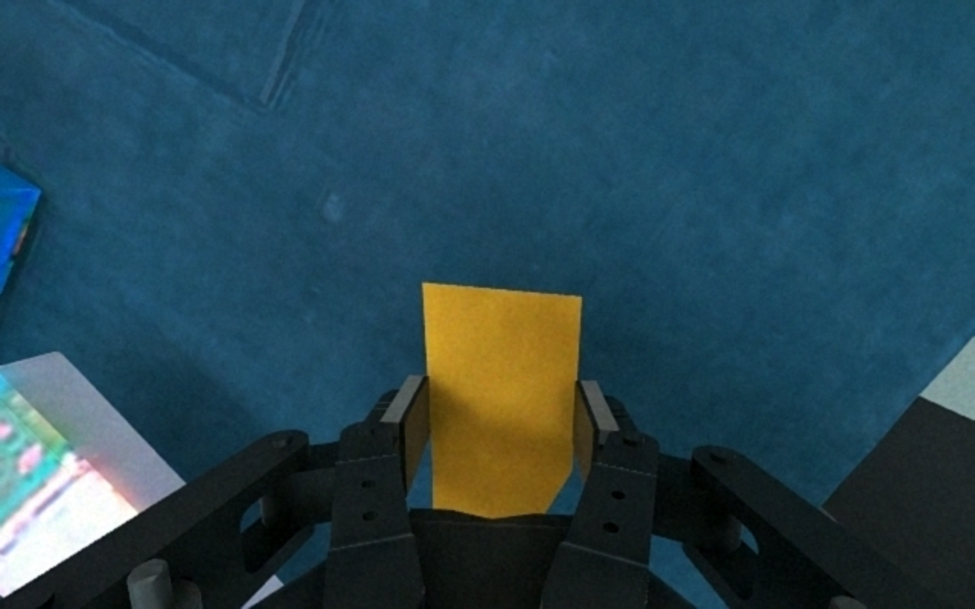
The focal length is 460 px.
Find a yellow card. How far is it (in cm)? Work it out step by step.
Pixel: (518, 416)
Edges: (429, 399), (574, 407)
Apparent size = sqrt((574 - 429)^2 + (407 - 399)^2) = 145 px
Physical size: about 4.8 cm
Depth = focal length * physical size / apparent size = 460 * 4.8 / 145 = 15.2 cm
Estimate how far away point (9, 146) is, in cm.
27.2
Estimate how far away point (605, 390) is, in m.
0.281
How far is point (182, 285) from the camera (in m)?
0.283
